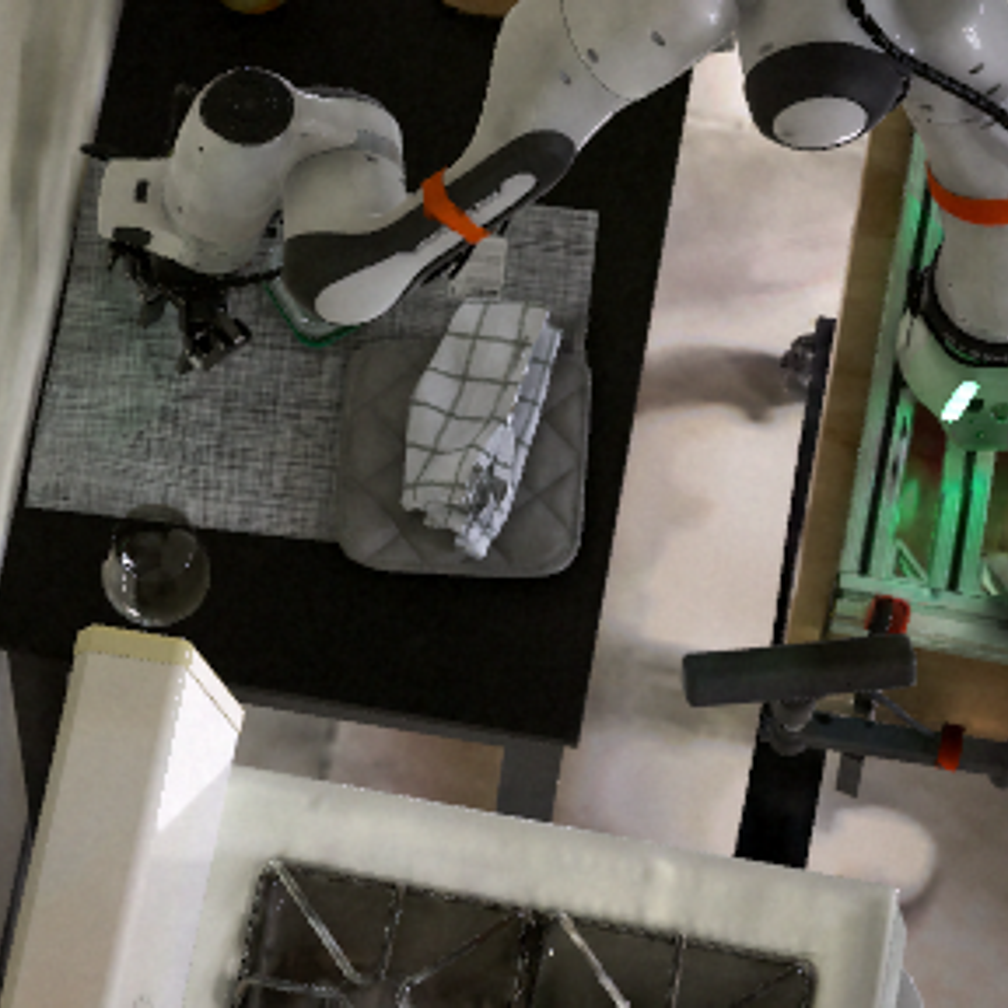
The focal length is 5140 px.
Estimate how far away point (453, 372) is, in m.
4.351
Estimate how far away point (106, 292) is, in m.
4.408
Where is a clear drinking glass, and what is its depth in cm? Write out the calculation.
Location: (162, 572)
Edges: (155, 504), (155, 626)
Size in pixels = 626 - 504 = 122 px
Physical size ≈ 10.1 cm
Depth = focal length · physical size / size in pixels = 5140 · 10.1 / 122 = 425.5 cm
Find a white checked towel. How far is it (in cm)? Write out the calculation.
Location: (495, 432)
Edges: (409, 399), (531, 437)
Size in pixels = √((531 - 409)² + (437 - 399)²) = 128 px
Physical size ≈ 10.8 cm
Depth = focal length · physical size / size in pixels = 5140 · 10.8 / 128 = 433.7 cm
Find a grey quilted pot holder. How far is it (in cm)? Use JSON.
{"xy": [554, 530], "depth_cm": 431.7}
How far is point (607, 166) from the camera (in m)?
4.461
